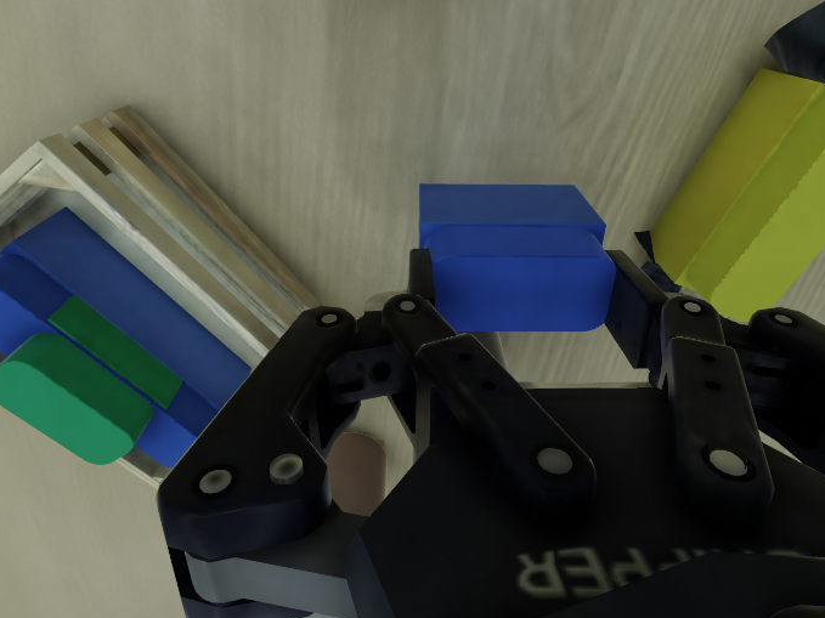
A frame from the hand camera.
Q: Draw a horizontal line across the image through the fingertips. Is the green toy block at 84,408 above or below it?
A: Below.
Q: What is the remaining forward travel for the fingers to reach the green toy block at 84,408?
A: Approximately 0.007 m.
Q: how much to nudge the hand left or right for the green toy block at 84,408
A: Left by 0.166 m.
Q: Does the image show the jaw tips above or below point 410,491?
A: Above.
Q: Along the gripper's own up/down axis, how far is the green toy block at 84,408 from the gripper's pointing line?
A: Down by 0.065 m.
